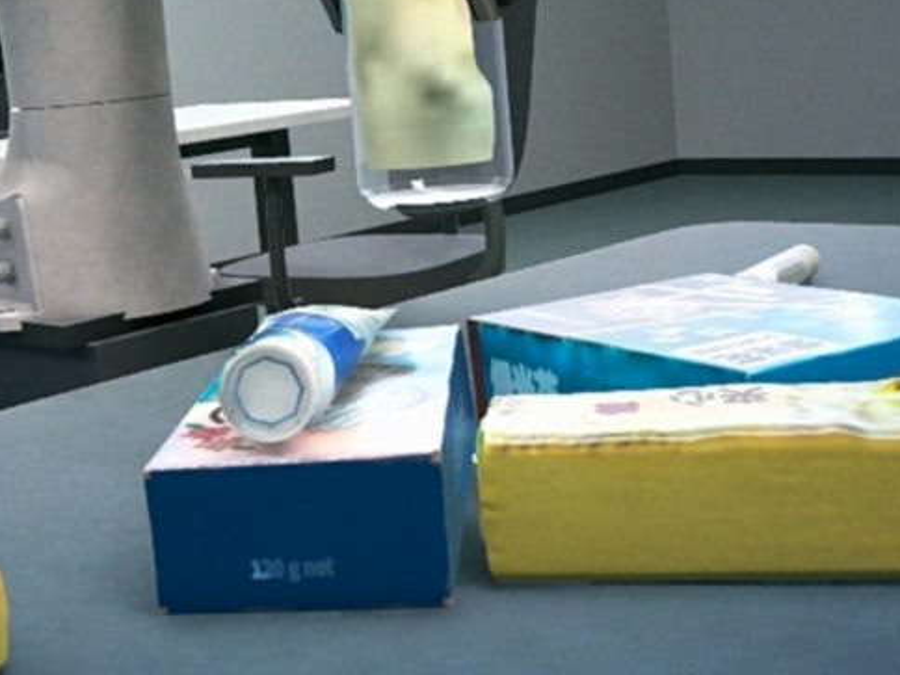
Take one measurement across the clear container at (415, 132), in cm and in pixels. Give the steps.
Real span ~ 5.6 cm
Edge pixels: (346, 56), (503, 42)
Span in pixels = sqrt((503 - 346)**2 + (56 - 42)**2) = 158 px
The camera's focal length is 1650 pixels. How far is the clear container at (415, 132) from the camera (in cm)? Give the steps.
Depth = focal length * real span / span in pixels = 1650 * 5.6 / 158 = 58.5 cm
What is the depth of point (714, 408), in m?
0.542
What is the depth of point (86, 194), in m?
1.068
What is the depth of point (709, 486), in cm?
51.6
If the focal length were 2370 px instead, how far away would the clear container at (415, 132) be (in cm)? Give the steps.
Depth = focal length * real span / span in pixels = 2370 * 5.6 / 158 = 84.0 cm
